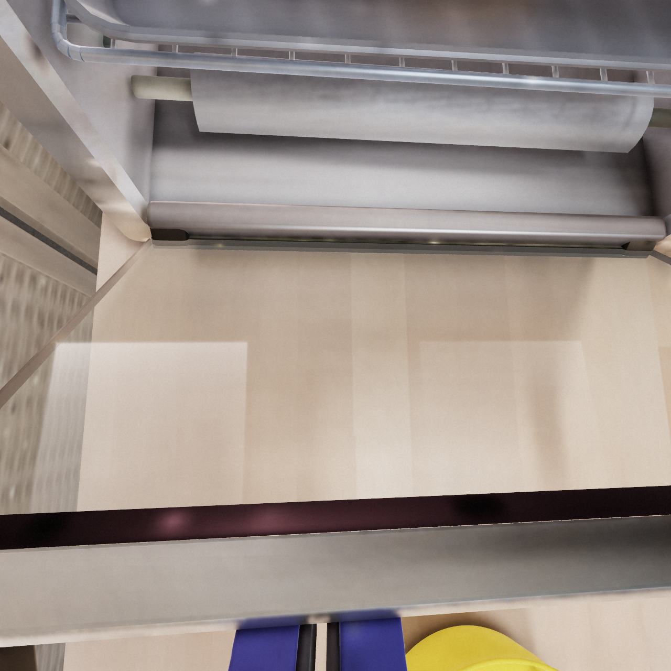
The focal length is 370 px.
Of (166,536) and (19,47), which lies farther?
(19,47)

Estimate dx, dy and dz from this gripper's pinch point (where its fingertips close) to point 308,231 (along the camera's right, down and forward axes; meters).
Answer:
(-0.011, -0.109, 0.117)

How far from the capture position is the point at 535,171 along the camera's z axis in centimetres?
22.1

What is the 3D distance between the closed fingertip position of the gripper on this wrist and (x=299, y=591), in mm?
21

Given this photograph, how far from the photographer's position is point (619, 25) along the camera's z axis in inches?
5.27

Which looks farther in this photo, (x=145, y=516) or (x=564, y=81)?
(x=564, y=81)

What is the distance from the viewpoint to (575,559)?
0.224ft

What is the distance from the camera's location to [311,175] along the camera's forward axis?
8.17 inches

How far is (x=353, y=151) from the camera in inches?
8.34

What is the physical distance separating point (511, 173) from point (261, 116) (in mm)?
146

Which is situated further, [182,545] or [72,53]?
[72,53]

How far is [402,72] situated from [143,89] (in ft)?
0.414

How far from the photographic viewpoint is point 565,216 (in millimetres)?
209

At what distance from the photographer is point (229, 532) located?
0.228 ft

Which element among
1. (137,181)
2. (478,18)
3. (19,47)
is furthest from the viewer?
(137,181)

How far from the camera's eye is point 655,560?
0.226 ft

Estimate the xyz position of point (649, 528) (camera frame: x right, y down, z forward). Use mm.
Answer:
(62, 38, 74)

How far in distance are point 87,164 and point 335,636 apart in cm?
17.4

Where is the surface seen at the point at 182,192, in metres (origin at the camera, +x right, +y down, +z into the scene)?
(-0.082, -0.077, 0.199)

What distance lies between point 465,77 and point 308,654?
16.1cm

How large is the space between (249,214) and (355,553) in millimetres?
168

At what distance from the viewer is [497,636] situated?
19.7 centimetres

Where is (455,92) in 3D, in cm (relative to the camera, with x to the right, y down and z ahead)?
(5.7, -11.7, 17.9)

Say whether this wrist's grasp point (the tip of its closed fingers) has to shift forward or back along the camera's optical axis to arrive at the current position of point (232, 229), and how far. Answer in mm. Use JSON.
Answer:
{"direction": "forward", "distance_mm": 114}

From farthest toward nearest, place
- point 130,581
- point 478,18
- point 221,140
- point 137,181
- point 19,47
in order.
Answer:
point 221,140, point 137,181, point 478,18, point 19,47, point 130,581

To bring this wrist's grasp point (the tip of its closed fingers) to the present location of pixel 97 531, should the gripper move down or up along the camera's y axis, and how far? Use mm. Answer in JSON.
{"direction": "up", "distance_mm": 18}

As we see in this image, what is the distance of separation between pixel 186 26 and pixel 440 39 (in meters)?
0.083
